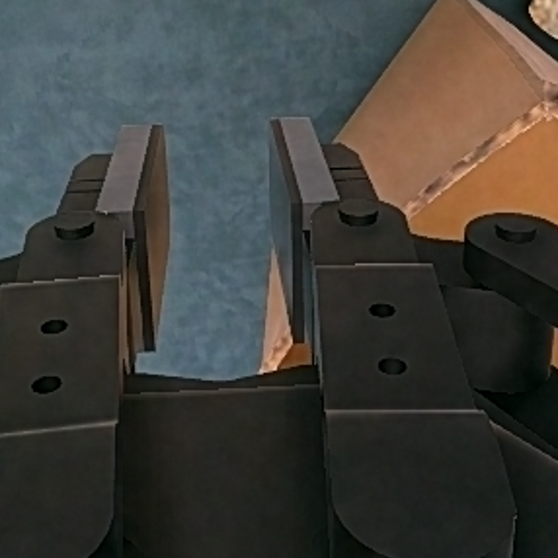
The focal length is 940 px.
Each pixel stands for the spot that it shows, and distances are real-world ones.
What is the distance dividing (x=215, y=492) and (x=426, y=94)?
22.7 centimetres

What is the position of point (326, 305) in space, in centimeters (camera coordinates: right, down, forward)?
(0.5, 0.2, 9.1)

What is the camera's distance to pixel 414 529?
0.205 ft

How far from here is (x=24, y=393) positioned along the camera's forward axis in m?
0.079

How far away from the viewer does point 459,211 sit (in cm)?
37.8

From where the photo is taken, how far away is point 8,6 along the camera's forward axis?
1.085 feet

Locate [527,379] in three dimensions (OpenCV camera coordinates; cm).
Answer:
(3.0, 1.2, 11.8)

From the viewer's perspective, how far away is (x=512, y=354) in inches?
4.56

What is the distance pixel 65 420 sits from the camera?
0.250ft

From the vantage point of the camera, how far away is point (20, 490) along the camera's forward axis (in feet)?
0.216

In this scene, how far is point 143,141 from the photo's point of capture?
146 millimetres

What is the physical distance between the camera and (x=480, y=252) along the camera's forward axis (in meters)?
0.111

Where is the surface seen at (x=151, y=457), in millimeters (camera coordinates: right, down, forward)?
(-11, 15, 82)
